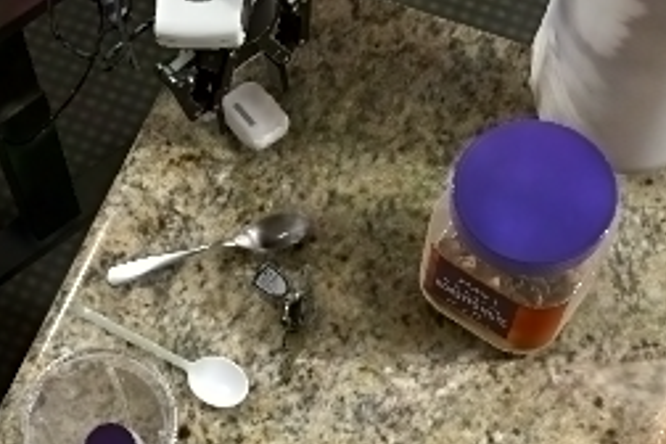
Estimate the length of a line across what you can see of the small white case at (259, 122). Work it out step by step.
Actual size ~ 5.9 cm
Endpoints: (233, 90), (274, 141)
Size in the image = sqrt((274 - 233)**2 + (141 - 90)**2) = 65 px
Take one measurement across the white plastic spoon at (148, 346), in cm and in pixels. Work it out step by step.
Actual size ~ 16.4 cm
Endpoints: (71, 308), (245, 395)
Size in the image = sqrt((245 - 71)**2 + (395 - 308)**2) = 195 px
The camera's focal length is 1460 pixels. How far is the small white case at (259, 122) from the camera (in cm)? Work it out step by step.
Distance = focal length * actual size / size in the image = 1460 * 5.9 / 65 = 132.5 cm
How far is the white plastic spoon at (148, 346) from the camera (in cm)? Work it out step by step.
Distance = focal length * actual size / size in the image = 1460 * 16.4 / 195 = 122.8 cm
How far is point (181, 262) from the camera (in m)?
1.223
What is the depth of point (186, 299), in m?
1.209
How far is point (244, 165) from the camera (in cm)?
125.1
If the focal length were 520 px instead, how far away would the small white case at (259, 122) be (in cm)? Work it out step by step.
Distance = focal length * actual size / size in the image = 520 * 5.9 / 65 = 47.2 cm
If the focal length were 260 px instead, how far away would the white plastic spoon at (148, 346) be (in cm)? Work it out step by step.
Distance = focal length * actual size / size in the image = 260 * 16.4 / 195 = 21.9 cm
